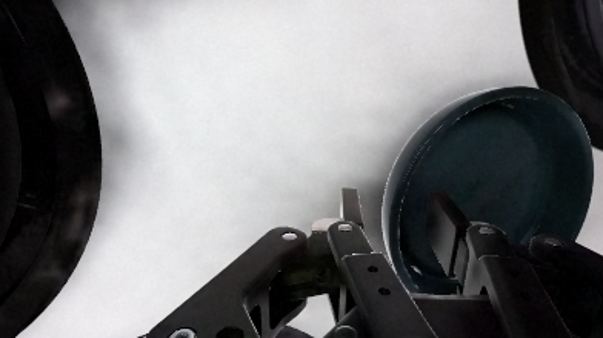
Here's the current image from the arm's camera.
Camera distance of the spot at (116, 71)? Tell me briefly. The depth of the spot at (116, 71) is 15.0 centimeters.
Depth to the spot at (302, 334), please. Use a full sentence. The range from the camera to the spot at (302, 334) is 21.1 centimeters.
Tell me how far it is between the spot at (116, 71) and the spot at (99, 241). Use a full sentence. Taking depth into account, the spot at (116, 71) and the spot at (99, 241) are 7.7 centimeters apart.
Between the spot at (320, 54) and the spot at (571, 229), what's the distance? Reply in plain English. Straight-line distance, the spot at (320, 54) to the spot at (571, 229): 18.0 centimeters.
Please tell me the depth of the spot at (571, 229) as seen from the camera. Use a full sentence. By my estimate, the spot at (571, 229) is 20.8 centimeters from the camera.
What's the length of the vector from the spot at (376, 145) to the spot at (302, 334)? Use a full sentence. In the real scene, the spot at (376, 145) and the spot at (302, 334) are separated by 11.8 centimeters, point to point.
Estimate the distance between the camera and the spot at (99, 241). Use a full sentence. Seen from the camera, the spot at (99, 241) lies at a depth of 17.0 centimeters.
